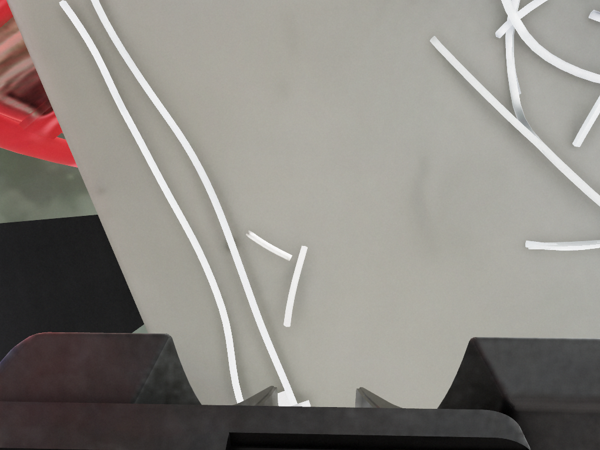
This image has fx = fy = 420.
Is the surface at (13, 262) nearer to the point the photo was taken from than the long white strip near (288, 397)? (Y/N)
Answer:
N
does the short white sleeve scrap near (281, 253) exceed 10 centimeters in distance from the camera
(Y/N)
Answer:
Y
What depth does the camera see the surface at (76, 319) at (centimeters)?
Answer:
39 centimeters
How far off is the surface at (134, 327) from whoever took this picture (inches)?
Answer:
19 inches
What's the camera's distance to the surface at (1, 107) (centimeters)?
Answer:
60 centimeters
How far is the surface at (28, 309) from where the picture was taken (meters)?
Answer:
0.33 meters
